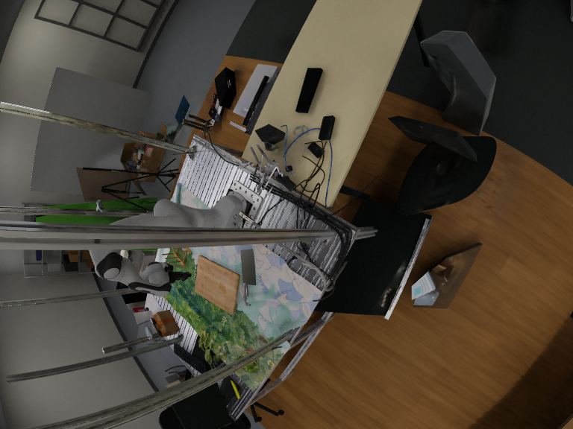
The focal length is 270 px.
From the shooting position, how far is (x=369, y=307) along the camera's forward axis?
138.4 cm

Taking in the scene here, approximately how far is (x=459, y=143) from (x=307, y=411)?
2336 mm

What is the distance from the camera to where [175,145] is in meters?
1.436

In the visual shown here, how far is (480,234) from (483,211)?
14.0 centimetres

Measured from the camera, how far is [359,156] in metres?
1.760

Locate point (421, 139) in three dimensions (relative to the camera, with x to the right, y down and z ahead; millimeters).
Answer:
(686, -382, 1197)

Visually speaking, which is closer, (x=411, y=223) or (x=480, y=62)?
(x=480, y=62)

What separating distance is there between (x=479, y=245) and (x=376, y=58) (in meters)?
1.113

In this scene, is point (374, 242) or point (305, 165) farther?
point (374, 242)

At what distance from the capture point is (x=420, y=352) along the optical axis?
1.458 meters

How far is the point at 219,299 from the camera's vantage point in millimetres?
1388

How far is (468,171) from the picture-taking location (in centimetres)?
100.4

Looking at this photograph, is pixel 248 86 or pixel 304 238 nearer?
pixel 304 238

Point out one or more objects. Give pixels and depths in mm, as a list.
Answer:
- kitchen knife (246, 259): 1298 mm
- patterned tablecloth (272, 302): 1205 mm
- wooden cutting board (220, 280): 1385 mm

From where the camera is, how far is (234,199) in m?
1.245

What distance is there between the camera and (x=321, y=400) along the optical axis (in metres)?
1.834

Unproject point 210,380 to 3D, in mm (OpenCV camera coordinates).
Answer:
(-251, 547, 728)

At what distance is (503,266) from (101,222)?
358.5 cm
